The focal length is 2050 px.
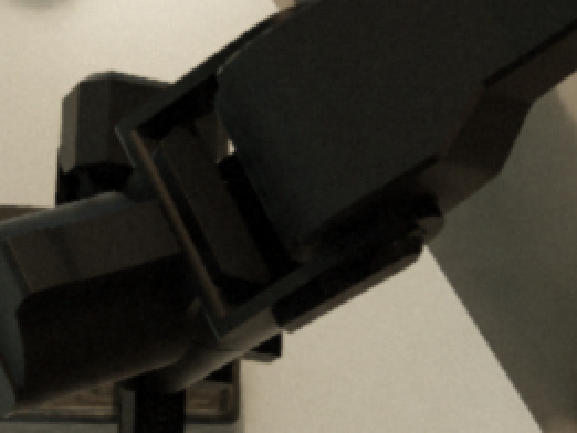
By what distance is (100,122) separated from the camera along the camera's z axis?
2.468 ft

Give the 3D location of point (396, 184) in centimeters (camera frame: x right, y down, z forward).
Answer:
(3.0, -0.9, 57.3)

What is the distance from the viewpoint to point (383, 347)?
84.4 centimetres

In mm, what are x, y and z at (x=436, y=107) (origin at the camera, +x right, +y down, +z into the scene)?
(41, -30, 571)

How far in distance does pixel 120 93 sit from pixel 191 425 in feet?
0.447

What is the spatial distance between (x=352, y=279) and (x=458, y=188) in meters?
0.042

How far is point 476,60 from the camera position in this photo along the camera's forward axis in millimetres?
569

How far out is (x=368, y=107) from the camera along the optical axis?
1.896 ft

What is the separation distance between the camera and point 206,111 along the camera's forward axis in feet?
2.083

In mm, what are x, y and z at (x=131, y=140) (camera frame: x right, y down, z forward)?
(-48, -23, 621)

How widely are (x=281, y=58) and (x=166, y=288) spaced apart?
8.0 centimetres

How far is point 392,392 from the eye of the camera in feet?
2.747

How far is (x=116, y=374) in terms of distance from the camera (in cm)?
62.1

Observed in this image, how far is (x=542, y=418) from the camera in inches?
63.89

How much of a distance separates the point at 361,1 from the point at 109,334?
12.4cm

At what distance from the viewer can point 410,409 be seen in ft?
2.739
